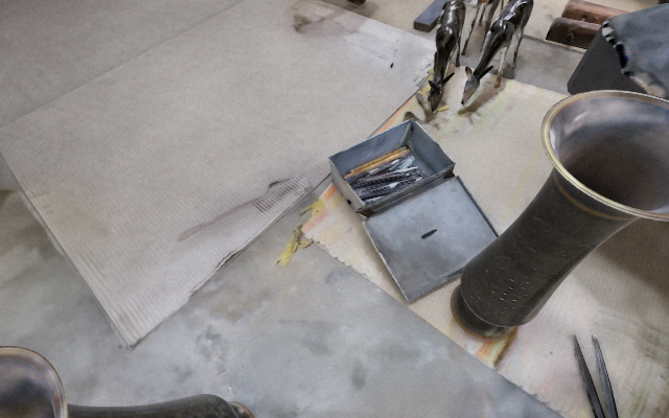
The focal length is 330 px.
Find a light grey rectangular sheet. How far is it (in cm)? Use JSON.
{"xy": [113, 153], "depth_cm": 74.0}
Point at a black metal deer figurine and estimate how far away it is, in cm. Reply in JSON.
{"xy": [516, 21], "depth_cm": 63.7}
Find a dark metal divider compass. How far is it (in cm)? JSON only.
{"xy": [592, 391], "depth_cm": 41.1}
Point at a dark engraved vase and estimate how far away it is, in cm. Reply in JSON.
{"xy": [607, 164], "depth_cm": 24.8}
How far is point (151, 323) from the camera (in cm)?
51.5
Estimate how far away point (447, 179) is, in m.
0.562
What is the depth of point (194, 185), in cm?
66.4
